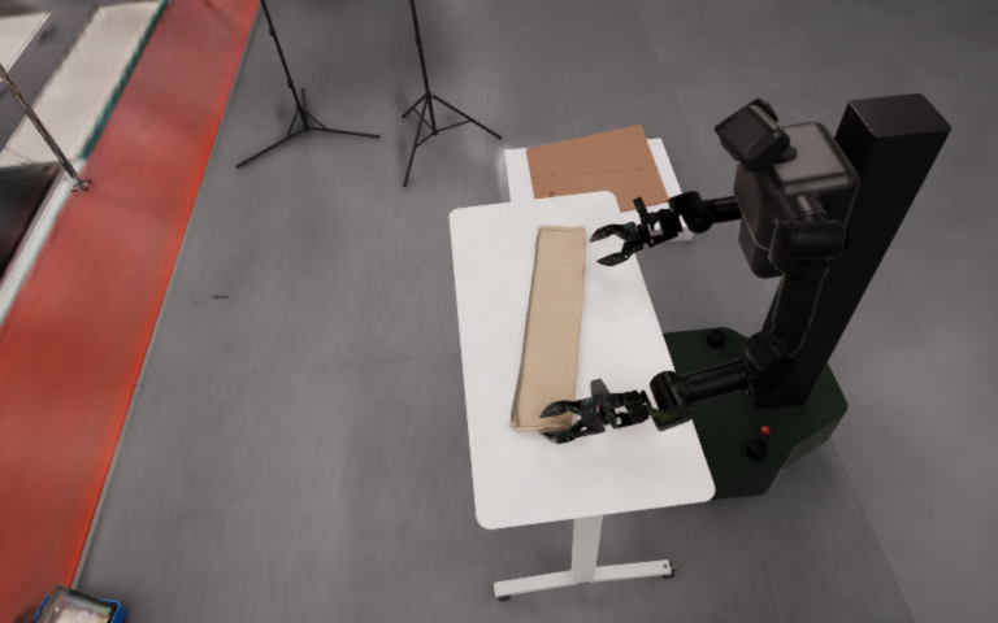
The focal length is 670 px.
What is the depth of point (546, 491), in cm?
168.2
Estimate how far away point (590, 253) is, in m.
2.214
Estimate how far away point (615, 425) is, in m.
1.700
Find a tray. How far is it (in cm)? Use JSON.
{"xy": [48, 614], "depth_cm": 225.3}
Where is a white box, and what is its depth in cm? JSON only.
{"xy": [524, 190], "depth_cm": 350.0}
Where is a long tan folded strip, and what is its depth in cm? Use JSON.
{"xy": [565, 262], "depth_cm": 218.2}
